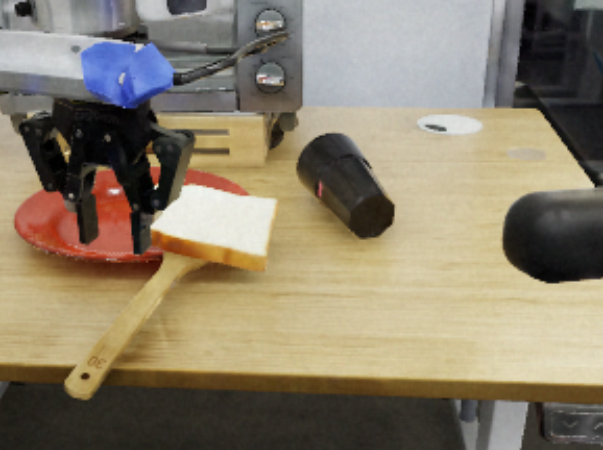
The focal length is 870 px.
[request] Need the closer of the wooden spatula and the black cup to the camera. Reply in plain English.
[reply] In the depth comparison of the wooden spatula and the black cup, the closer one is the wooden spatula.
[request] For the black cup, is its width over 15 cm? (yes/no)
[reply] No
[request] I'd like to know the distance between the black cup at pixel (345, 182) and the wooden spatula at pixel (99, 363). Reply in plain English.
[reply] Measured point to point, the black cup at pixel (345, 182) and the wooden spatula at pixel (99, 363) are 35.8 cm apart.
